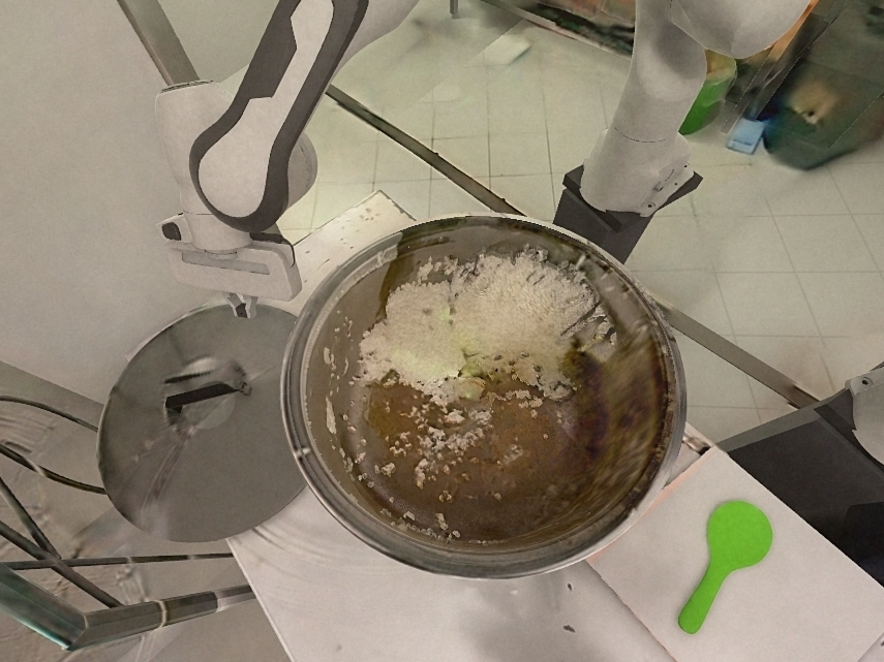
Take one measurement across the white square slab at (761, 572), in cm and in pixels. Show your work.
True size ~ 27.1 cm
Edges: (680, 661), (807, 522)
Size in the image = sqrt((807 - 680)**2 + (661 - 522)**2) = 188 px
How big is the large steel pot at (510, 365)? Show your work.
True size ~ 48.0 cm
Edges: (280, 396), (687, 396)
Size in the image = 687 - 280 = 407 px
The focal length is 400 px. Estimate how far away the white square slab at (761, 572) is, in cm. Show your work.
Depth = focal length * true size / size in the image = 400 * 27.1 / 188 = 57.7 cm
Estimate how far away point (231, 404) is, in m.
0.71
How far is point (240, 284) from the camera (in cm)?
58.2
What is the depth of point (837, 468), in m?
0.64
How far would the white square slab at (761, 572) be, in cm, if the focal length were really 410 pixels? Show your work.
Depth = focal length * true size / size in the image = 410 * 27.1 / 188 = 59.1 cm
